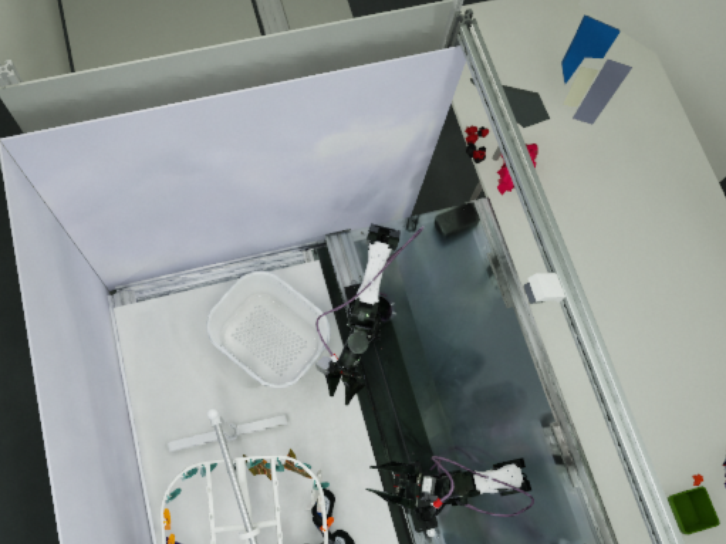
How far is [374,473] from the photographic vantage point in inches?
89.30

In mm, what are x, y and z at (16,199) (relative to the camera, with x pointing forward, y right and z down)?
(1552, -747, -157)

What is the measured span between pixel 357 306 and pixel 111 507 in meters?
0.831

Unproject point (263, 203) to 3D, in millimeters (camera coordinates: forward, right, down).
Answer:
(2171, -295, -202)

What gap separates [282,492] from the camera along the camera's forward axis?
2.222 m

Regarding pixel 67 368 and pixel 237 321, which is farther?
pixel 237 321

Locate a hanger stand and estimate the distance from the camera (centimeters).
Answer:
(219,435), 172.4 centimeters

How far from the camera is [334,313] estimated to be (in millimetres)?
2448

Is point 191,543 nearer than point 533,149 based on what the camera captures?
Yes

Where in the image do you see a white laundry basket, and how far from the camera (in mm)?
[267,335], 2385 mm

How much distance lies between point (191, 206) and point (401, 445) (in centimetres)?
98.3

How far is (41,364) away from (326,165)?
95.6 cm

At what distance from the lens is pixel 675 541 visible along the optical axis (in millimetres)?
1313

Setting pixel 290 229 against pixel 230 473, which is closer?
pixel 230 473

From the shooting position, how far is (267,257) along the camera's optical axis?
8.259 ft

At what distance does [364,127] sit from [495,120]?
0.440m

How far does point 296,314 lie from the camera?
7.907ft

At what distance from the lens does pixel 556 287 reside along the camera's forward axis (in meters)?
1.454

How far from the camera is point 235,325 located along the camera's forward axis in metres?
2.386
